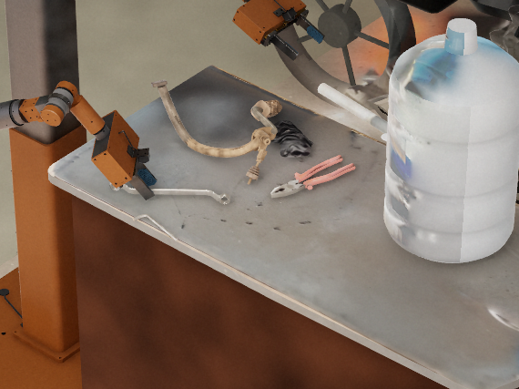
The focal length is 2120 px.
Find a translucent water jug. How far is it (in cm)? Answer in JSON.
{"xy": [447, 221], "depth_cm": 428.7}
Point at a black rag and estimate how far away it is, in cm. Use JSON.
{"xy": [293, 139], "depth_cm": 470.7}
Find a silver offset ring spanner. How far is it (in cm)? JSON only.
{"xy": [202, 191], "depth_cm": 457.2}
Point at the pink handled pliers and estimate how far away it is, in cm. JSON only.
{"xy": [290, 186], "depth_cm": 458.7}
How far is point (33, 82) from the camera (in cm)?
490.8
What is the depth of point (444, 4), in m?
6.16
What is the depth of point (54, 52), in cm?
486.3
